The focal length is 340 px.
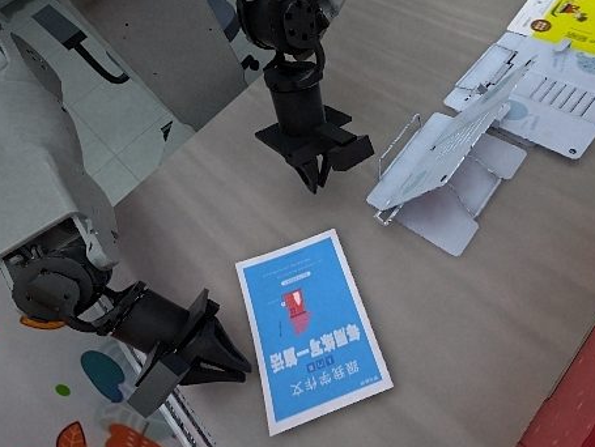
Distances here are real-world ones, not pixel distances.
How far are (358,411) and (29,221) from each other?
0.417 m

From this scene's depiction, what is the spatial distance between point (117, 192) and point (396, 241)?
1.638m

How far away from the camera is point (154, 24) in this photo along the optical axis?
0.593 meters

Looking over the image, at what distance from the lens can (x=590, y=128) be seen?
43.5cm

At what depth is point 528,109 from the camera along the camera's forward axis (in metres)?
0.482

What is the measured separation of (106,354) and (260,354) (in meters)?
0.263

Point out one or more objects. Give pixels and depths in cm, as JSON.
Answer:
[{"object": "white folding reading stand", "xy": [464, 173], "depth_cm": 48.9}, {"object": "blue book", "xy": [302, 311], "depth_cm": 47.0}]

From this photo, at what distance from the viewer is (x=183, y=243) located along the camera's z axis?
596 millimetres

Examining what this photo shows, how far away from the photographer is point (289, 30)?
12.17 inches

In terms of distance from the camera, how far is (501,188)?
0.465 meters

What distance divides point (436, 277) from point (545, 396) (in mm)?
178

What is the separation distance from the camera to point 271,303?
0.486 metres

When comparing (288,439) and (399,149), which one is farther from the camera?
(399,149)

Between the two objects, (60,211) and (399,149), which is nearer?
(60,211)

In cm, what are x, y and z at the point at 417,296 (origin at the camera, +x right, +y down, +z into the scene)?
(16.9, 9.9, 44.7)

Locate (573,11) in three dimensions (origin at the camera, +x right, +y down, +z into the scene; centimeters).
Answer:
(51.3, -39.4, 53.6)

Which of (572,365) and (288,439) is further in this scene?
(288,439)

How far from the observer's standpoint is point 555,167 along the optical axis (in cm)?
45.1
